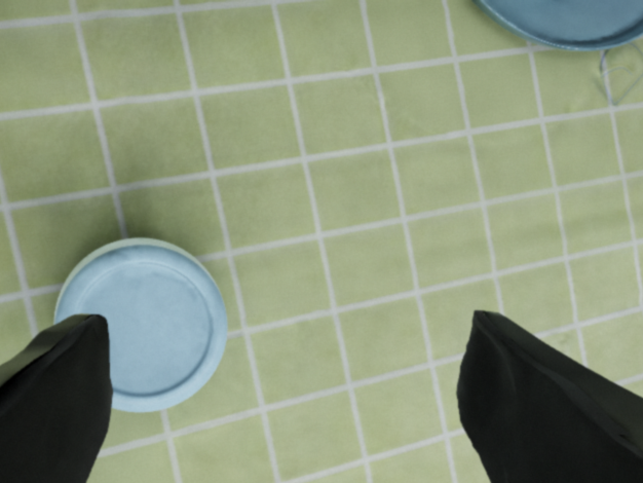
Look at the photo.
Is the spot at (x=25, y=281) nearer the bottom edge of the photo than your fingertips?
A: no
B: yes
A

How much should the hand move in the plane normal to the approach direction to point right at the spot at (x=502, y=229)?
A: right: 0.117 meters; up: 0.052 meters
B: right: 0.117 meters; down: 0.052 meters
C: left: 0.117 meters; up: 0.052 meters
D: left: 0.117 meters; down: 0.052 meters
B

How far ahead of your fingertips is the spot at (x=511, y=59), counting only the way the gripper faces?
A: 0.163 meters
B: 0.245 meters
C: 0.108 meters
B

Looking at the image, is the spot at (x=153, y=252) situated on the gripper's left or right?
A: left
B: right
A

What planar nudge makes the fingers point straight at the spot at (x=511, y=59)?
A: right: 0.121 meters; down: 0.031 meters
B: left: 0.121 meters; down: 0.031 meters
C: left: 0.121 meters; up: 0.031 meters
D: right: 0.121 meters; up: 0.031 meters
D

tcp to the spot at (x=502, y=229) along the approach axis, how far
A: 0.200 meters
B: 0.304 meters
A

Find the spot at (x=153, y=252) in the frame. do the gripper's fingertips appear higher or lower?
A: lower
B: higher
A

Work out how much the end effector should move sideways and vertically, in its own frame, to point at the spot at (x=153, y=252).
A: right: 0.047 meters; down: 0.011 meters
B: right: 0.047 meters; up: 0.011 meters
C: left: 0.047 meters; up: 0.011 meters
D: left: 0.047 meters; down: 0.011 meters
D

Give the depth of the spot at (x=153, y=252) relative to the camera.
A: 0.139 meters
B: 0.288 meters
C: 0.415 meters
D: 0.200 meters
D

